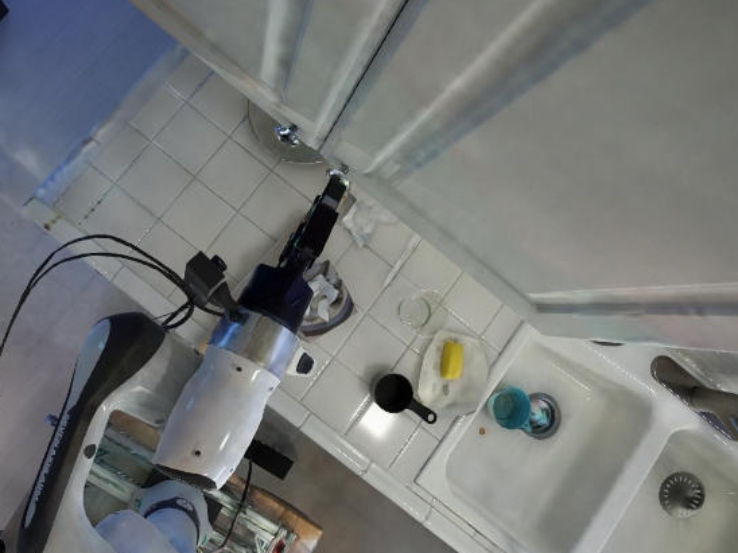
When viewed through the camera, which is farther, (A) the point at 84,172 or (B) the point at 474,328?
(B) the point at 474,328

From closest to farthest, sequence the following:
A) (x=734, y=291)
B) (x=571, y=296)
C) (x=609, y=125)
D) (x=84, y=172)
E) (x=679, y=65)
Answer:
1. (x=679, y=65)
2. (x=609, y=125)
3. (x=734, y=291)
4. (x=571, y=296)
5. (x=84, y=172)

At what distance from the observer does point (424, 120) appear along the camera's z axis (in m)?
0.497

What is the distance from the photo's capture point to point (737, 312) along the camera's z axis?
1.493ft

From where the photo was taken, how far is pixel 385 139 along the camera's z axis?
22.12 inches

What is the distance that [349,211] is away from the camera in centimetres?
120.5

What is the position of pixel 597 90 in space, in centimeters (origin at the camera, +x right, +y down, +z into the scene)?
(12.4, -10.3, 33.7)

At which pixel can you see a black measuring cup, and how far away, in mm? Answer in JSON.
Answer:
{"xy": [389, 388], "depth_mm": 1232}

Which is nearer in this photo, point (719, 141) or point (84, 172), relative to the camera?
point (719, 141)

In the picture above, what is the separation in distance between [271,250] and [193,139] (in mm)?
282

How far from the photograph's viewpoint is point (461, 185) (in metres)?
0.547

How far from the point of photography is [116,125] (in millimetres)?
1121

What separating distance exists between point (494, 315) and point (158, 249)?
71.2 cm

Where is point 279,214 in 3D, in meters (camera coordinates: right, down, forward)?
(-0.188, -0.128, 1.194)

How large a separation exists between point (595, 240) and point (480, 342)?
2.693 ft

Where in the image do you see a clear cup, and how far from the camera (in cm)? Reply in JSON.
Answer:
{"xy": [424, 311], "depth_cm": 124.5}

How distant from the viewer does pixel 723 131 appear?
1.017 feet

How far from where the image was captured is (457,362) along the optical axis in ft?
4.059

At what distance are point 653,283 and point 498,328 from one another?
2.686 ft
